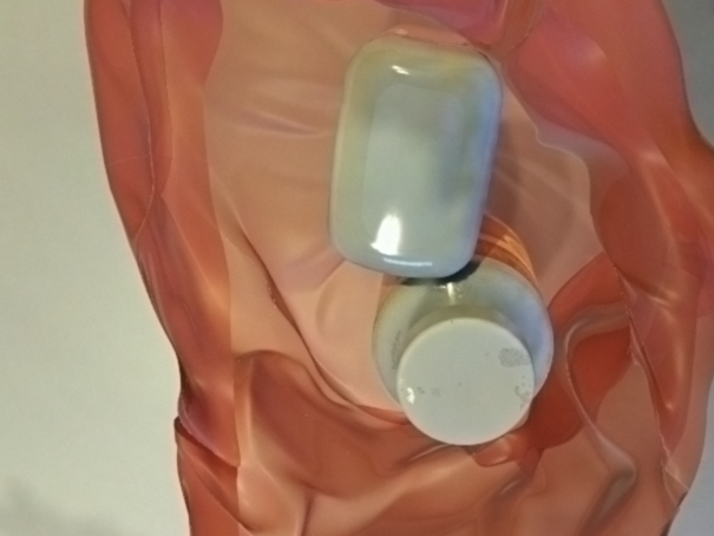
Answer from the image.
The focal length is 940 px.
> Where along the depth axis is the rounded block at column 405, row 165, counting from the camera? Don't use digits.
Twenty-four centimetres.
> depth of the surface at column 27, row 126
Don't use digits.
Thirty-five centimetres.
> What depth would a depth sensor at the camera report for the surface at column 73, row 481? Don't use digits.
Thirty-nine centimetres.
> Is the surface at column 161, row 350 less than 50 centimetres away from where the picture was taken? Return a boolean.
True
